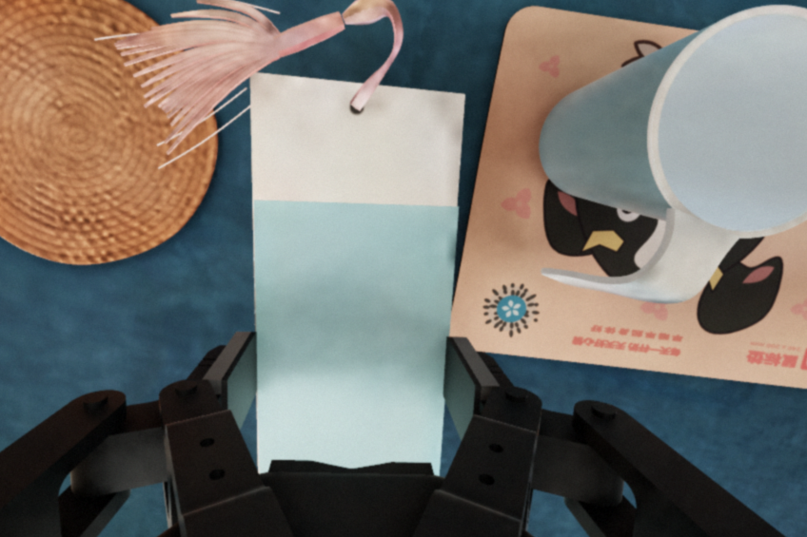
Question: How should I move, left or right, to get my gripper in line with the light blue cup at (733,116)?
Answer: right

Question: What's the approach-axis offset to the light blue cup from the fingertips?
Answer: 0.053 metres

